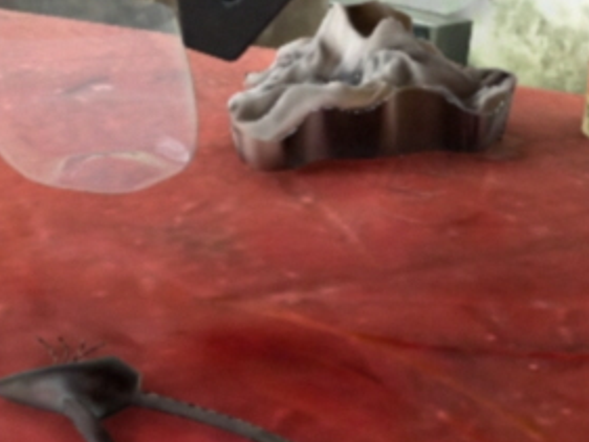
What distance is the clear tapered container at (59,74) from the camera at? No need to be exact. 31 cm
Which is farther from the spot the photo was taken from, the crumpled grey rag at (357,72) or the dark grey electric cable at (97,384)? The crumpled grey rag
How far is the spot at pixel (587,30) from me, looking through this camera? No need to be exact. 187 cm
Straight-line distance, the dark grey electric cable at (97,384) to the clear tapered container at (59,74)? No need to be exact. 13 cm
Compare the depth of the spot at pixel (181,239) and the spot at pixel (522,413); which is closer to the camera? The spot at pixel (522,413)
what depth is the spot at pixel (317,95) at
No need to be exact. 37 cm
